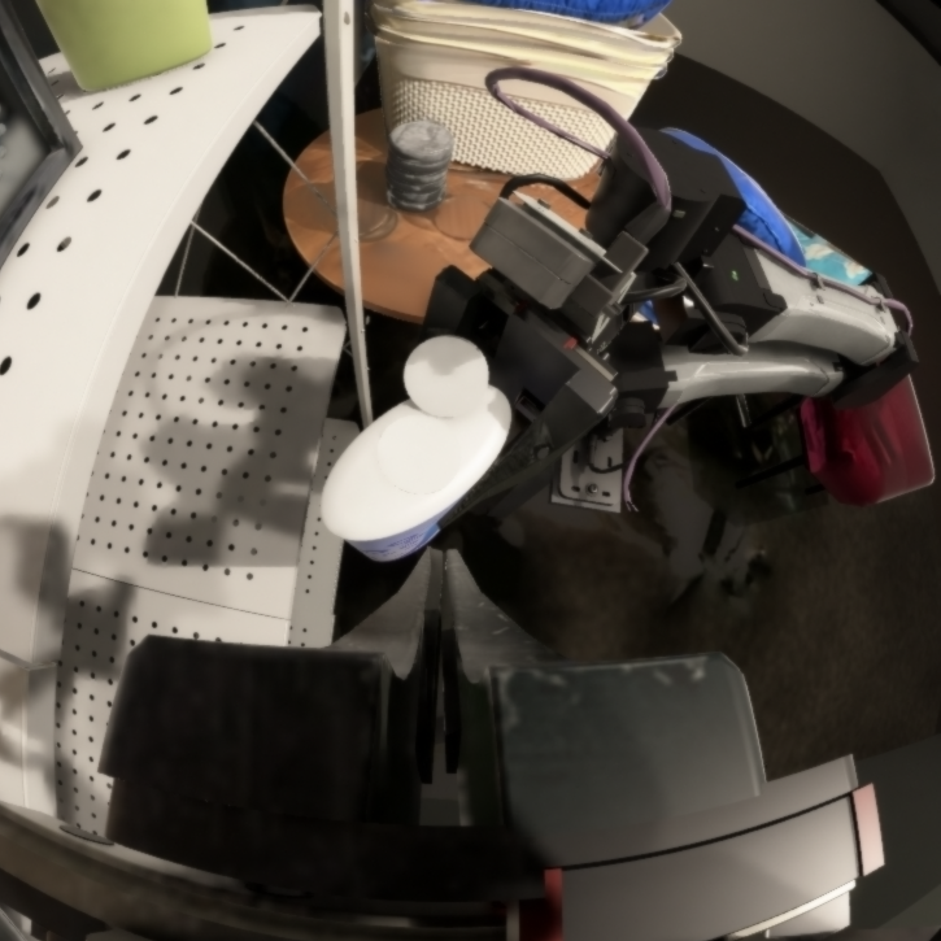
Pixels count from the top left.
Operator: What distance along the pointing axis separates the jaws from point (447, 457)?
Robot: 7.6 centimetres
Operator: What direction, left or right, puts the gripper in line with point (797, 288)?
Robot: Right
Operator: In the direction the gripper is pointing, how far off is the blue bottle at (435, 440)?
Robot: 8.2 centimetres
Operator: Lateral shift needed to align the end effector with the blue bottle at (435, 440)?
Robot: 0.3 centimetres to the left
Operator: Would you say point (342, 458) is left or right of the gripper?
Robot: Left
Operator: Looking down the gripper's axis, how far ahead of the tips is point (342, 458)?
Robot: 7.4 centimetres
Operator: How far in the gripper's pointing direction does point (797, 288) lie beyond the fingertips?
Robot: 19.8 centimetres
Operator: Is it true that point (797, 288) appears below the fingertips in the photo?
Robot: No
